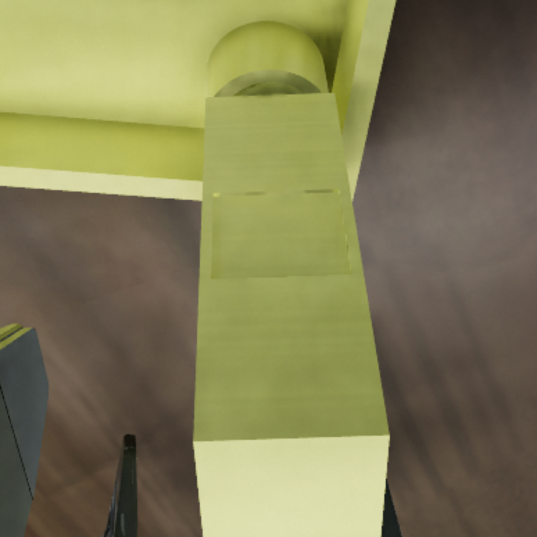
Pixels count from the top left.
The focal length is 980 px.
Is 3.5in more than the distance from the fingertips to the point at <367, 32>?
no

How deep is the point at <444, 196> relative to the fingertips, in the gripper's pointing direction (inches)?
around 5.9in

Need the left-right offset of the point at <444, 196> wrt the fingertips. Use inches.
2.1in to the right

